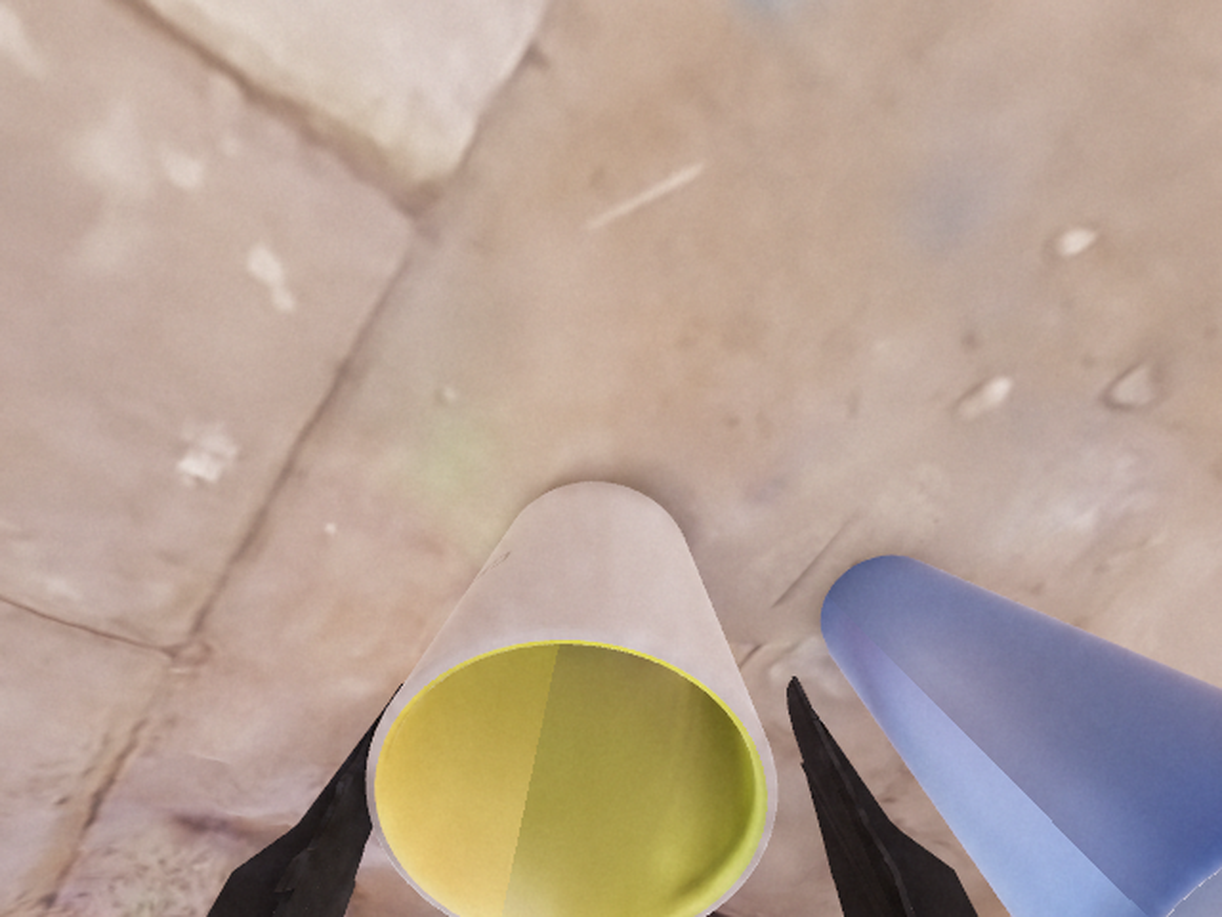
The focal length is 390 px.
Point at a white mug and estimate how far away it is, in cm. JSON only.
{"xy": [606, 694], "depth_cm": 14.9}
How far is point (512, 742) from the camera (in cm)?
12.2
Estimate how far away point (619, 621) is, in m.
0.07
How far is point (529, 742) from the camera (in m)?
0.12
